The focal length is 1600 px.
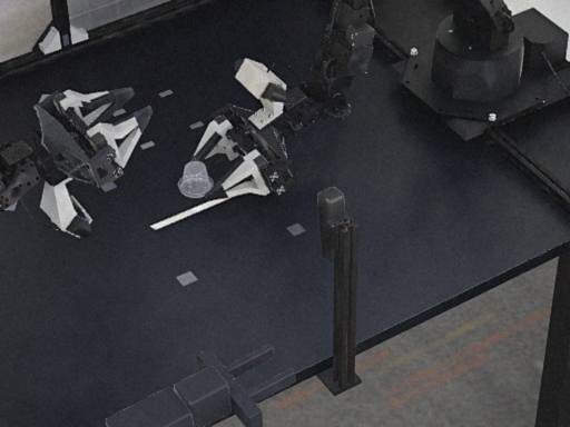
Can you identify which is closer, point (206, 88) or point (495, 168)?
point (495, 168)

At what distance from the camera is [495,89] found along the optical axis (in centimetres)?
226.4

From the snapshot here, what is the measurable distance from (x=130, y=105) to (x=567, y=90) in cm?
63.0

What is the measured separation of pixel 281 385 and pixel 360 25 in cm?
66.6

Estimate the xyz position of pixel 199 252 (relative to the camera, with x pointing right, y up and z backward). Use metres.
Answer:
(-0.112, -0.052, -2.104)

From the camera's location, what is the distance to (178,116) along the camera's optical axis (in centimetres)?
231.9

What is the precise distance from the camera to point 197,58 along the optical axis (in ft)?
7.948

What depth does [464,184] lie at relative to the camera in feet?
7.219

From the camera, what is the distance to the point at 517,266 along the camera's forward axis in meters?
2.080

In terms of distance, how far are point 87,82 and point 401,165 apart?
19.54 inches

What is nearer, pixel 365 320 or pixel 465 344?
pixel 365 320

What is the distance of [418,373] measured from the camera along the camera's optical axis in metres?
2.942

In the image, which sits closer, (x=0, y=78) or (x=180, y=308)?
(x=180, y=308)

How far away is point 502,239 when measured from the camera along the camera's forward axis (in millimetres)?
2116

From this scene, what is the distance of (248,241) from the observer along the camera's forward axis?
211.9 cm

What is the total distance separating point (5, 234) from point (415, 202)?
0.554 metres

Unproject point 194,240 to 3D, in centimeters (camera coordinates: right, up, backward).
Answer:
(-12.0, -3.6, -212.2)
